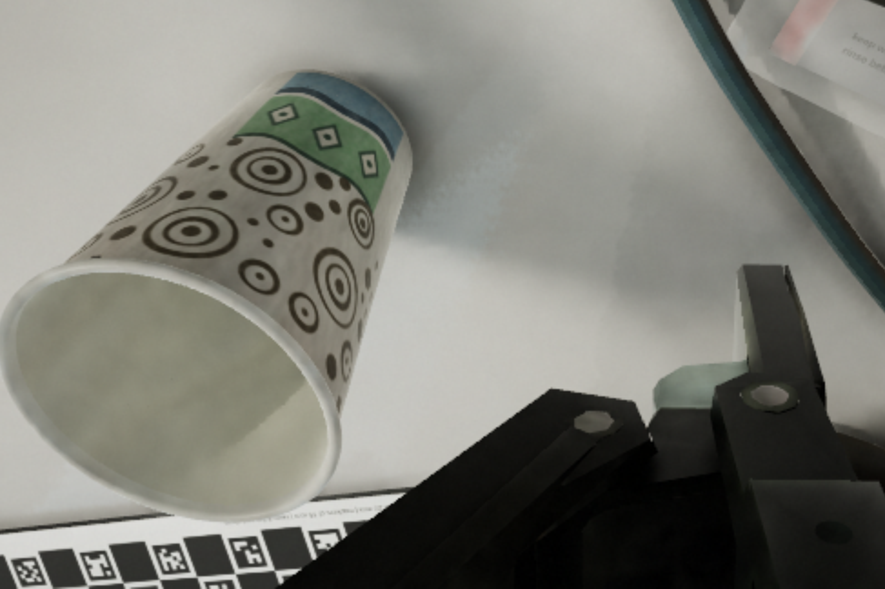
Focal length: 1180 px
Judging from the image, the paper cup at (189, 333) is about 11.8 cm long.
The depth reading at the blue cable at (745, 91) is 32.5 cm.
